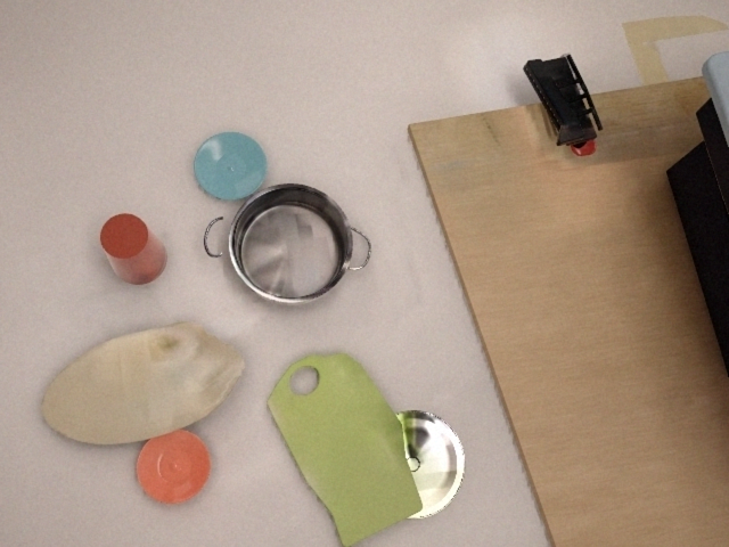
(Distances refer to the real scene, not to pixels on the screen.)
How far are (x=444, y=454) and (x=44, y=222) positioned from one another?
367mm

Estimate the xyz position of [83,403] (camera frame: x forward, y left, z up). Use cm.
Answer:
(61.5, 21.0, -9.8)

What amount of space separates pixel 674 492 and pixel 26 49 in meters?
0.641

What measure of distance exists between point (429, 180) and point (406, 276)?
0.273 feet

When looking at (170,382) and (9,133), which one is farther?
(9,133)

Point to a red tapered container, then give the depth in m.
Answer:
(140, 264), 0.613 m

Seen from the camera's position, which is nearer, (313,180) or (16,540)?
(16,540)

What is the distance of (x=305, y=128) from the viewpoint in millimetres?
699

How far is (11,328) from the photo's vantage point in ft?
2.086

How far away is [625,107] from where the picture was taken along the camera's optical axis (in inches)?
28.40

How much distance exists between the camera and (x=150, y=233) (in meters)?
0.609

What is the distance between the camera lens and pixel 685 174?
0.680 metres

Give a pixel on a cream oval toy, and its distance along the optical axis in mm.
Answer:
(193, 364), 632 mm

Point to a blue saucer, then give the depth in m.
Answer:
[229,168], 0.683 m

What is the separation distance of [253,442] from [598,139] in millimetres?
387

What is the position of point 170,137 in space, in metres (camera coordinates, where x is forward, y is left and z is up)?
(0.686, 0.162, 0.114)

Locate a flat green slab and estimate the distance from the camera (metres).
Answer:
(376, 486), 0.627 metres

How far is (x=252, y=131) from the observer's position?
0.694 metres

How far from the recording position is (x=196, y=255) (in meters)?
0.664

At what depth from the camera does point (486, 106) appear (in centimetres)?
72.1

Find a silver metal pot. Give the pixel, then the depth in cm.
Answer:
[270,255], 66.8 cm
